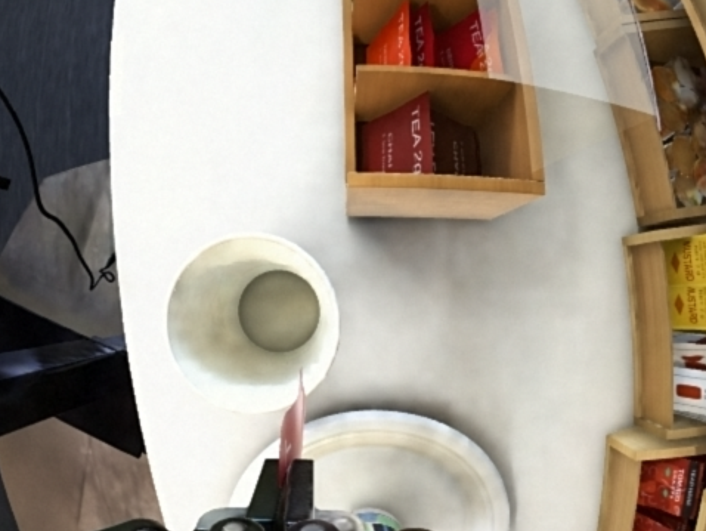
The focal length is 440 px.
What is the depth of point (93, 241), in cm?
120.7
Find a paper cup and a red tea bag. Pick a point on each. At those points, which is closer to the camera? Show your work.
Paper cup: pixel (257, 317), depth ≈ 31.5 cm
Red tea bag: pixel (291, 420), depth ≈ 12.0 cm
Compare the depths: 12.0 < 31.5
Closer to the camera: red tea bag
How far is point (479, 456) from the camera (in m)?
0.298
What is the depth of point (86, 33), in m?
1.188
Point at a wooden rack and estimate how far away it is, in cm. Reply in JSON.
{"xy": [647, 280], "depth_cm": 28.3}
